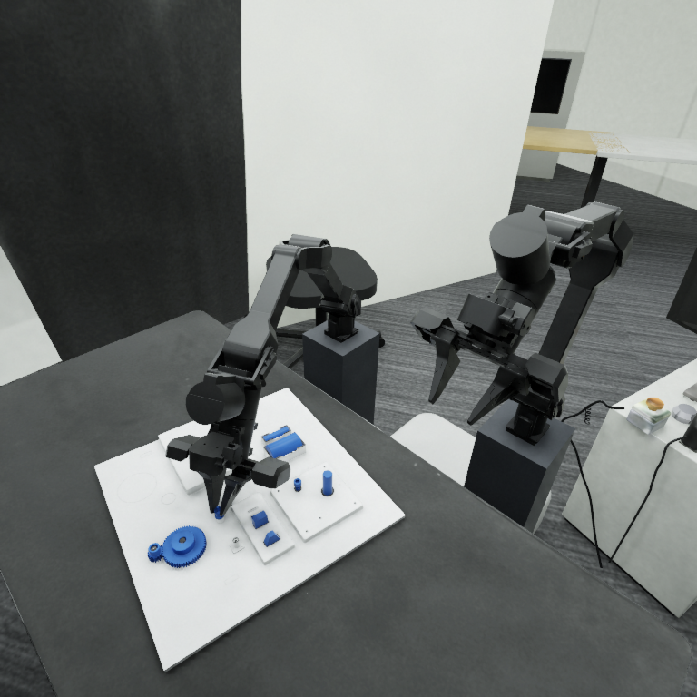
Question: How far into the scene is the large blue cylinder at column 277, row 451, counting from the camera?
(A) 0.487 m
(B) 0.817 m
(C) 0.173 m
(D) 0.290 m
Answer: (B) 0.817 m

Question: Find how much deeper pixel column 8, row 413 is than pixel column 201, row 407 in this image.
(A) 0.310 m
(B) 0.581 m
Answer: (A) 0.310 m

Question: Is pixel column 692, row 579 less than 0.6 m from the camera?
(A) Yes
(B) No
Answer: (B) No

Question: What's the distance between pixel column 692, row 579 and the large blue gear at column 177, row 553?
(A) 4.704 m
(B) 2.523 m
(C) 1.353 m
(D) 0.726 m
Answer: (C) 1.353 m

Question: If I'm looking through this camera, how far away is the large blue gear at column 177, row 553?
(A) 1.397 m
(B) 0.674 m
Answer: (B) 0.674 m

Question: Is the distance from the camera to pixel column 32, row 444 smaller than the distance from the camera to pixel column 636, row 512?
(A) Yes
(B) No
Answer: (A) Yes

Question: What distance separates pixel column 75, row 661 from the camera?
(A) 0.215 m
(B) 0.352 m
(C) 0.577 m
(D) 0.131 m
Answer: (C) 0.577 m

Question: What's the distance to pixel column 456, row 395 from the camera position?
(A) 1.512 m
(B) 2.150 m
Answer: (B) 2.150 m

